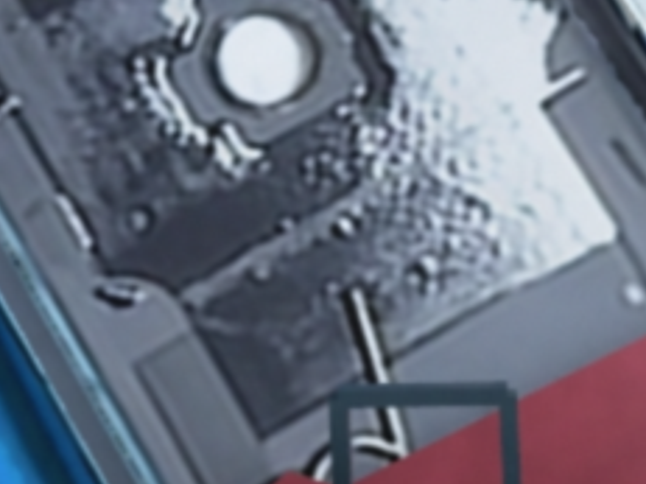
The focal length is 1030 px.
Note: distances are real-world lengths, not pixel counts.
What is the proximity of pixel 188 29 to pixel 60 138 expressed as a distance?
0.063 ft

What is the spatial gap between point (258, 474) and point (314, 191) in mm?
32

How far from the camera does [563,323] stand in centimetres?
11.3

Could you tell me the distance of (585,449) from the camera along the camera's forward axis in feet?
0.35

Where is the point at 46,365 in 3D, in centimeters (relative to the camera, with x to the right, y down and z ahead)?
(-2.8, 1.3, 11.3)

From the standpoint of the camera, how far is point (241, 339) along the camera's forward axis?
11.6cm

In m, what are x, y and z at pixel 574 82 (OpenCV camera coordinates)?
(0.029, -0.019, 0.120)

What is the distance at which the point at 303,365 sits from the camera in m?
0.12

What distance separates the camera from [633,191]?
11.6 cm

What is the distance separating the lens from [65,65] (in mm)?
127

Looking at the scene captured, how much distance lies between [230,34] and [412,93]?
0.072ft

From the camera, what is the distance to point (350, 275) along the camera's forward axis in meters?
0.12

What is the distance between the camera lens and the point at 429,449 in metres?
0.11

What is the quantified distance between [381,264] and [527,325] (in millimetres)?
18

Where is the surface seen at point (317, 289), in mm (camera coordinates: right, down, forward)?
(0, 5, 117)

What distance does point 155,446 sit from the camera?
0.11 metres
